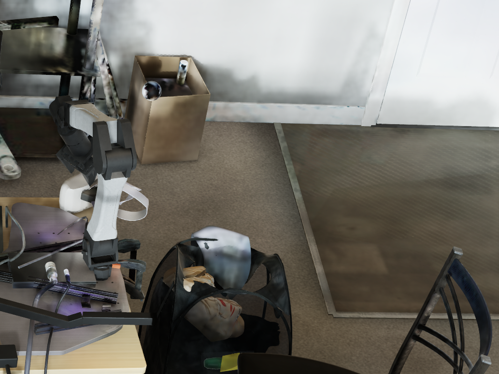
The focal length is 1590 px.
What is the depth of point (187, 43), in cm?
602.8
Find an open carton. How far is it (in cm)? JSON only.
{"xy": [169, 136], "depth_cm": 590.5}
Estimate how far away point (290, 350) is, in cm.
455.3
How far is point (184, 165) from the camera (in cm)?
598.7
